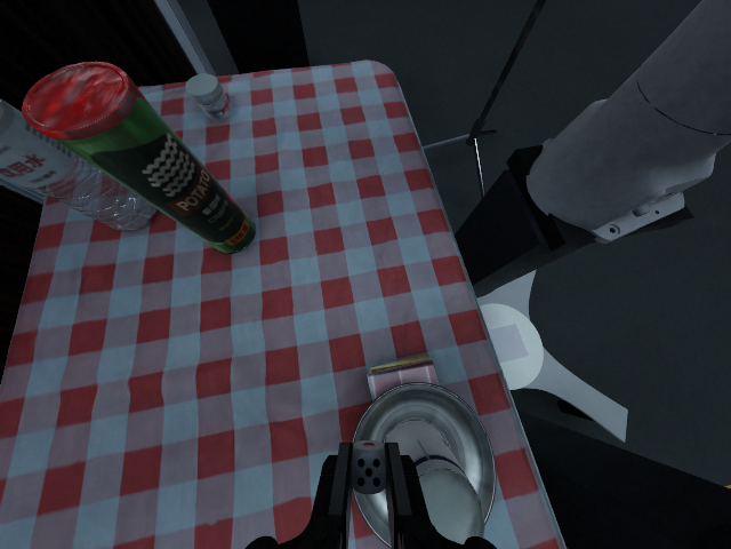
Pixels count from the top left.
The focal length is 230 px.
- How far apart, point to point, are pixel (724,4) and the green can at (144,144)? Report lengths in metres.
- 0.447 m.
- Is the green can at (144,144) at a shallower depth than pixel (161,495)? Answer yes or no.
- Yes.
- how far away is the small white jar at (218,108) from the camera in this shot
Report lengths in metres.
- 0.404 m.
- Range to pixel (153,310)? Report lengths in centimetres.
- 31.3 cm.
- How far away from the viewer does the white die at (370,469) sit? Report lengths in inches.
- 4.5 in.
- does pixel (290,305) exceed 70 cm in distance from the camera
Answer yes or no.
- No.
